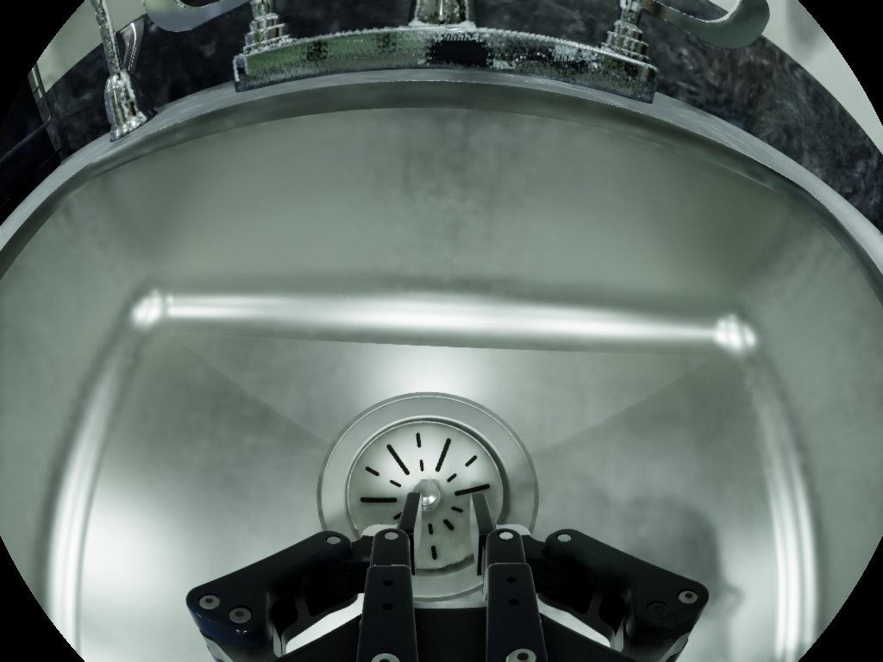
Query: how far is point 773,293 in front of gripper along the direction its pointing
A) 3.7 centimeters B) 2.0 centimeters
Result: B) 2.0 centimeters
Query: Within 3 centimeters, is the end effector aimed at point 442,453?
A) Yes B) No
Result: A) Yes
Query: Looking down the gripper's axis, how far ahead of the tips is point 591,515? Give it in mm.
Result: 9 millimeters
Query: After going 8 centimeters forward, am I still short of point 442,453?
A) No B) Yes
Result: A) No
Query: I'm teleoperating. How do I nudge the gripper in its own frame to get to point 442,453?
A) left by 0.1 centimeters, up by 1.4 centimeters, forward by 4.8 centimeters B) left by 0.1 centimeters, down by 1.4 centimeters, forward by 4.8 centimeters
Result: A) left by 0.1 centimeters, up by 1.4 centimeters, forward by 4.8 centimeters
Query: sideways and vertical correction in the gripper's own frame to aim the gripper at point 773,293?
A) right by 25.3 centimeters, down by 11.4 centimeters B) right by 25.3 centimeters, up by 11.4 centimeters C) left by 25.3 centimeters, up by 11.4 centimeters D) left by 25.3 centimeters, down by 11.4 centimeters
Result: B) right by 25.3 centimeters, up by 11.4 centimeters
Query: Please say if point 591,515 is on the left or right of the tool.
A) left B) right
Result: B) right
